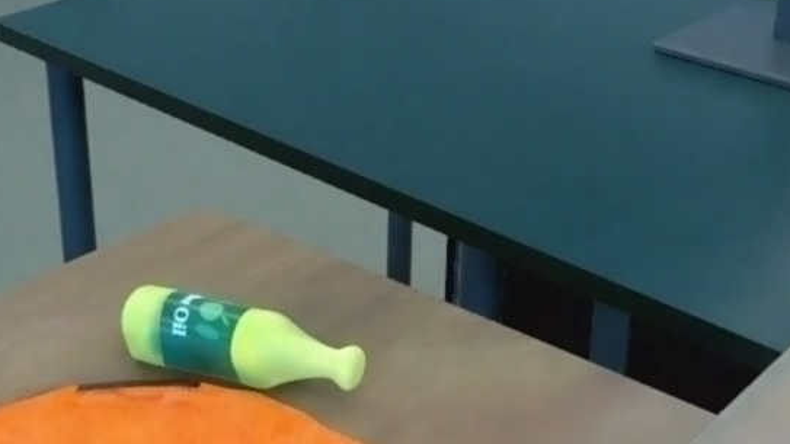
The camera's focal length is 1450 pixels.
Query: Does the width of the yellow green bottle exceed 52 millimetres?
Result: no
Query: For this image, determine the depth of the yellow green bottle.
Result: 601 millimetres
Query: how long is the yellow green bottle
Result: 107 millimetres
